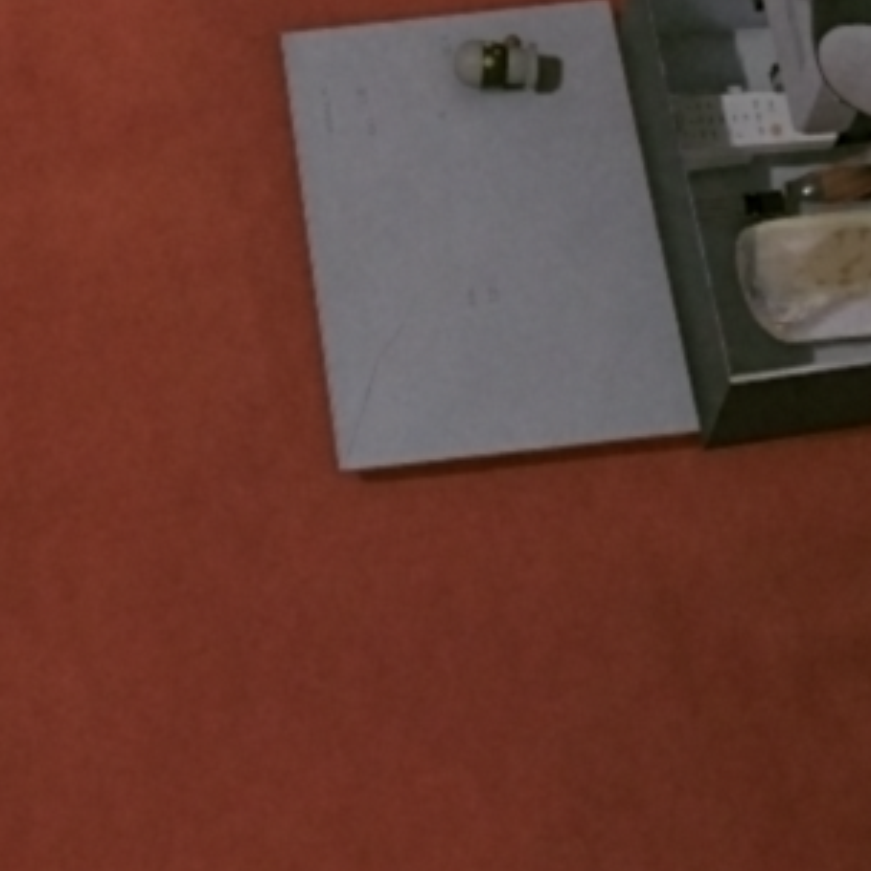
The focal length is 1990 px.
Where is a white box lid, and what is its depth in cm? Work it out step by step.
Position in the image: (487, 240)
Opposite edges: (310, 257), (652, 211)
Size in the image = sqrt((652 - 310)**2 + (257 - 211)**2) = 345 px
Physical size ~ 24.7 cm
Distance from the camera = focal length * physical size / size in the image = 1990 * 24.7 / 345 = 142.5 cm
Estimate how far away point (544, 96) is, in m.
1.473
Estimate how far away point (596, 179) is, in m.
1.447
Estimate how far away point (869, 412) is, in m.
1.398
